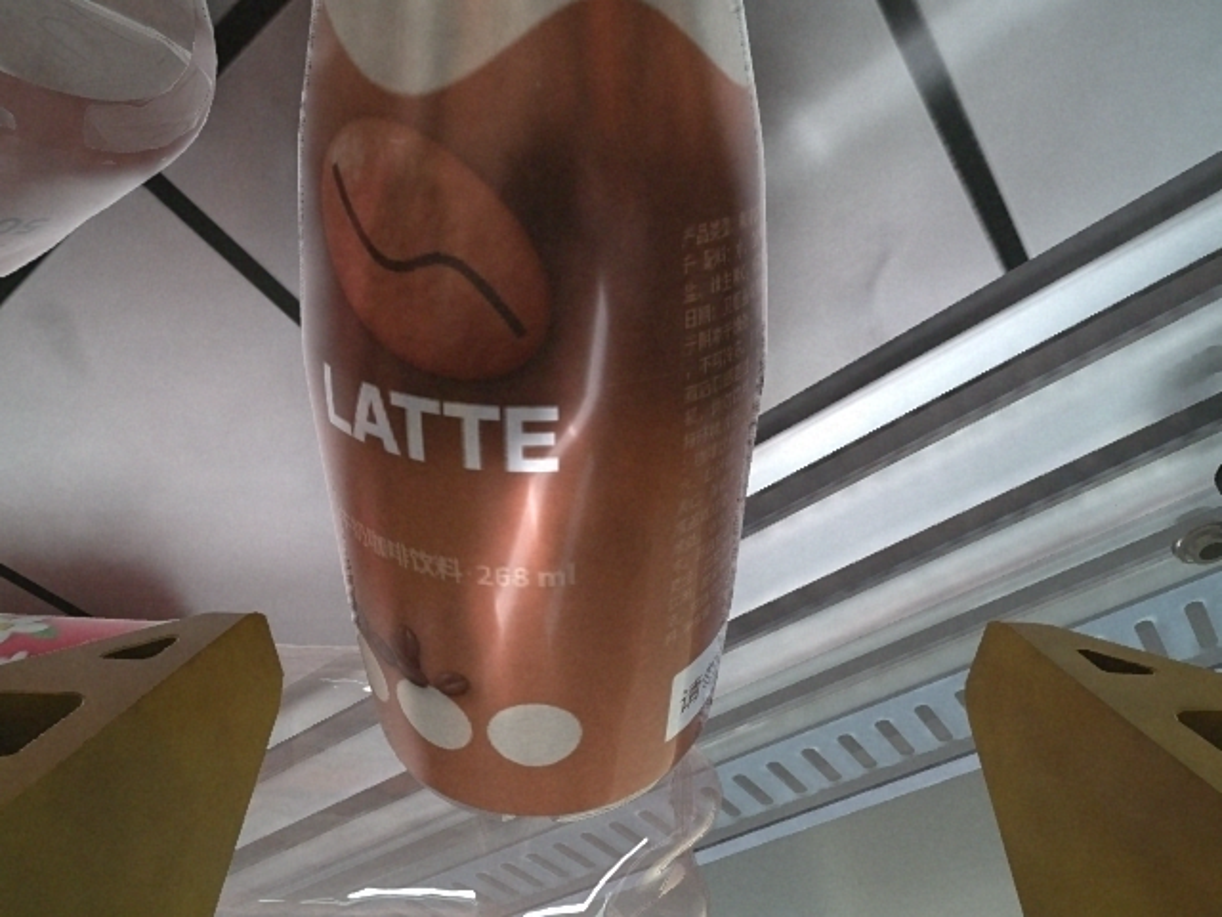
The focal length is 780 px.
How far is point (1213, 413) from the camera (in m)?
0.152
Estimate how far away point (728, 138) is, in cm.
7.4
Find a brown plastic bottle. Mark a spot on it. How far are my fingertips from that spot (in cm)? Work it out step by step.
Where the fingertips would meet: at (612, 646), depth: about 9.4 cm
Brown plastic bottle: at (508, 402), depth: about 7.5 cm
Forward = object depth - fingertip depth = 7.5 - 9.4 = -1.9 cm
Right of the fingertips: about -1.0 cm
Down from the fingertips: about -2.8 cm
Total distance = sqrt(forward^2 + right^2 + down^2) = sqrt((-1.9)^2 + (-1.0)^2 + (-2.8)^2) = 3.5 cm
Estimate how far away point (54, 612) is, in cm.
17.6
